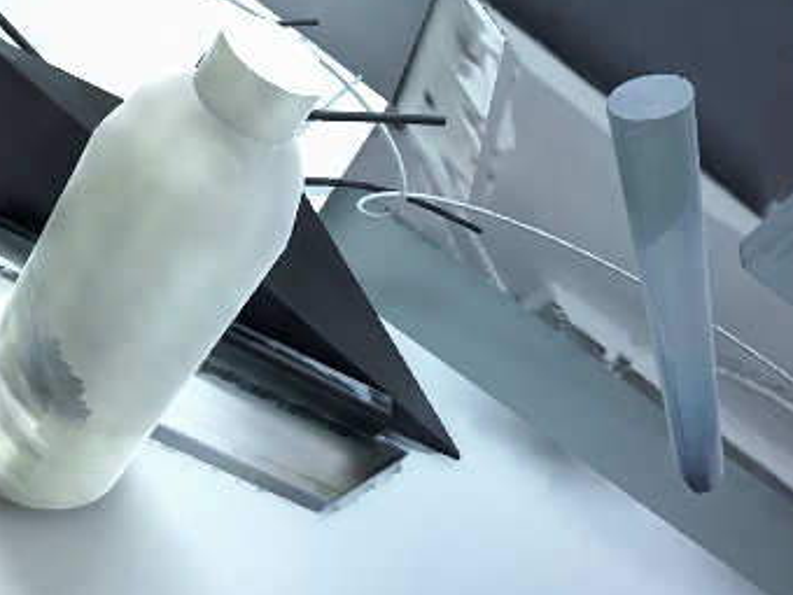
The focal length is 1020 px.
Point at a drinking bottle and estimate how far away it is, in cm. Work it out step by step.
Position in the image: (68, 397)
Opposite edges: (51, 214), (239, 312)
Apparent size = √((239 − 51)² + (312 − 214)²) = 212 px
True size ≈ 6.9 cm
Depth = focal length × true size / apparent size = 1020 × 6.9 / 212 = 33.2 cm
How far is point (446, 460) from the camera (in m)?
0.570
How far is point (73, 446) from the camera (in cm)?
37.3
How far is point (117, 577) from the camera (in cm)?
40.4
